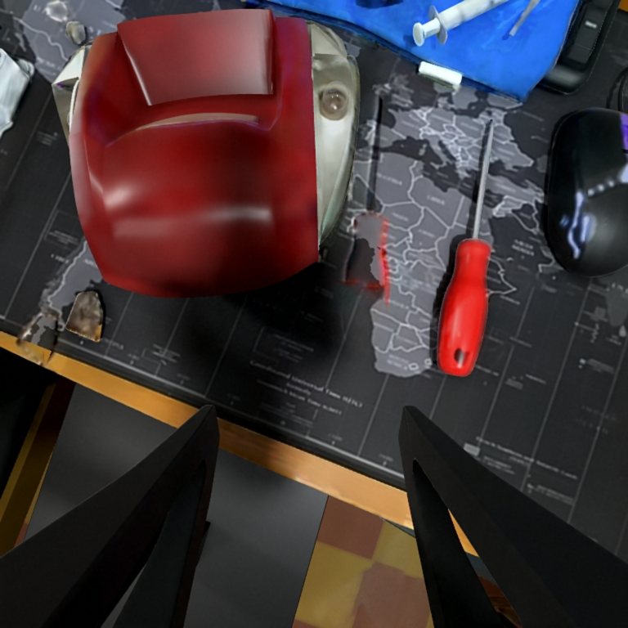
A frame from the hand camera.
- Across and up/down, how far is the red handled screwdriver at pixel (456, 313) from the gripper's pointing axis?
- 9.7 centimetres right, then 3.5 centimetres down.
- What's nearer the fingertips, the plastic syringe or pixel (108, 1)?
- The plastic syringe.
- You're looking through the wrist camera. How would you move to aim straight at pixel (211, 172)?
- 4.4 centimetres left, then 5.7 centimetres up.
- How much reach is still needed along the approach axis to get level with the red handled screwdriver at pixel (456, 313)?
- About 12.7 centimetres.
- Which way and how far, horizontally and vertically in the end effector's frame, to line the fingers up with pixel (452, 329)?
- 9.4 centimetres right, then 4.4 centimetres down.
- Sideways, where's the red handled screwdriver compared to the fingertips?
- 9.7 centimetres right.
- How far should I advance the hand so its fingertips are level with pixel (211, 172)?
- About 9.5 centimetres.
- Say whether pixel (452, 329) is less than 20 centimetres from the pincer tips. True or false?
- True.
